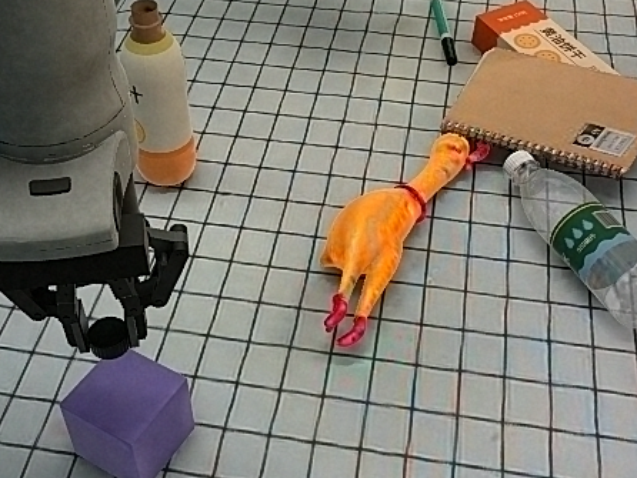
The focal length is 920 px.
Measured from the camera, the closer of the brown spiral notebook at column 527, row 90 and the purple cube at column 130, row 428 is the purple cube.
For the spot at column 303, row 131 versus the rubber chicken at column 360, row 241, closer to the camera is the rubber chicken at column 360, row 241.
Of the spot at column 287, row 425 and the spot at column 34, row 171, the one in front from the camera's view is the spot at column 34, row 171.
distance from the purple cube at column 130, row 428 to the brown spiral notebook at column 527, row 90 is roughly 59 cm
